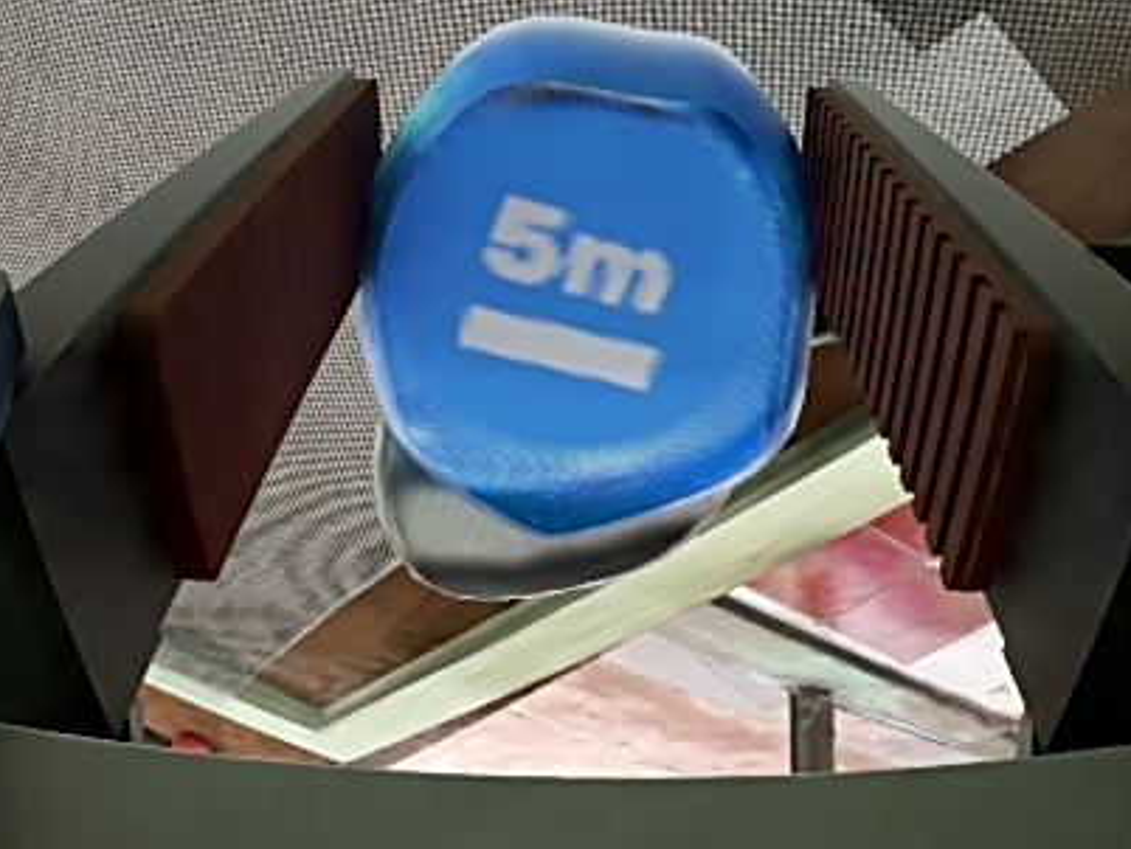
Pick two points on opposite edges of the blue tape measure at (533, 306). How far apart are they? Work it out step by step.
Actual size ≈ 5.4 cm
Edges: (357, 327), (818, 273)
Apparent size = √((818 - 357)² + (327 - 273)²) = 464 px
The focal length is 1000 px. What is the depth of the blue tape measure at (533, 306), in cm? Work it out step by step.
Depth = focal length × actual size / apparent size = 1000 × 5.4 / 464 = 11.6 cm
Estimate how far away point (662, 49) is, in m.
0.105
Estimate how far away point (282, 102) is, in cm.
10.2
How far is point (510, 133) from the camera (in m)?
0.102
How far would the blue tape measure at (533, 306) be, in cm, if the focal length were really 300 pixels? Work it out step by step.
Depth = focal length × actual size / apparent size = 300 × 5.4 / 464 = 3.5 cm
